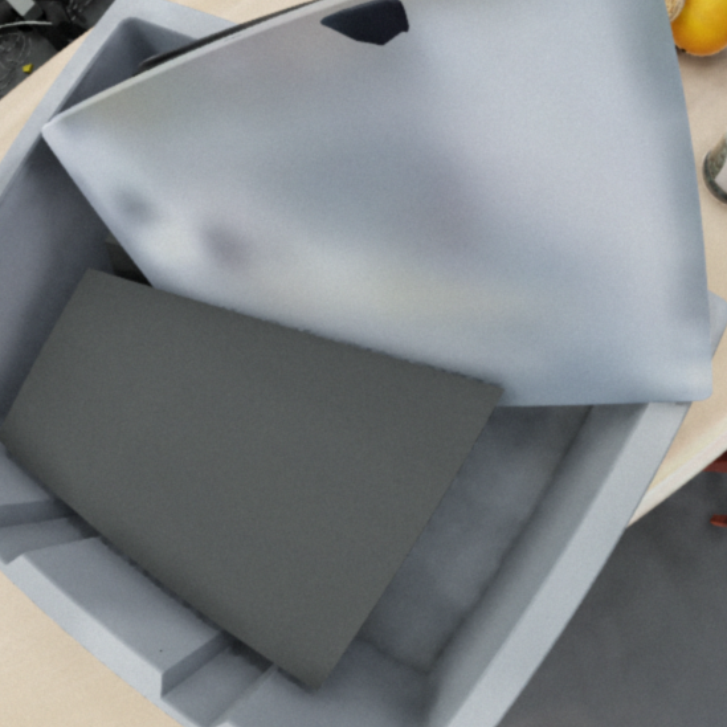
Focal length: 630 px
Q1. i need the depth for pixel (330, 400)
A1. 29.5 centimetres

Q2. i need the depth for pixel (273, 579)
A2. 28.6 centimetres

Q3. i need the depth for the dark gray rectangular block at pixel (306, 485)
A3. 29.1 centimetres

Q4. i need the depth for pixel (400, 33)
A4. 17.4 centimetres

